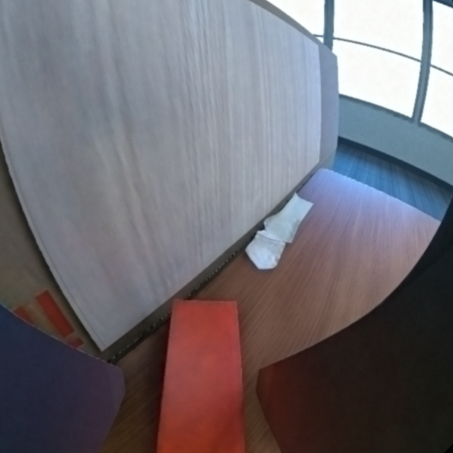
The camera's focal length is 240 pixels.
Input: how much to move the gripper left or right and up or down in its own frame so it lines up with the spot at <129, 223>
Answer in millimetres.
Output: 22 millimetres to the left and 58 millimetres up
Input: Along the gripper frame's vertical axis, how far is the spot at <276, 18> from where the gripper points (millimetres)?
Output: 201 millimetres up
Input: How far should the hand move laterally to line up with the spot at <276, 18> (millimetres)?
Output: 61 millimetres to the right
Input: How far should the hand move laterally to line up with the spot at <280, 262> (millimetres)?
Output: 54 millimetres to the right
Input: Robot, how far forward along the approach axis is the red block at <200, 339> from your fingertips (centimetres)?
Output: 1.3 centimetres
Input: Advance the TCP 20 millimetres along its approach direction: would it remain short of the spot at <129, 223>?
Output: no
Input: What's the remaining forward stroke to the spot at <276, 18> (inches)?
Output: 1.9 inches
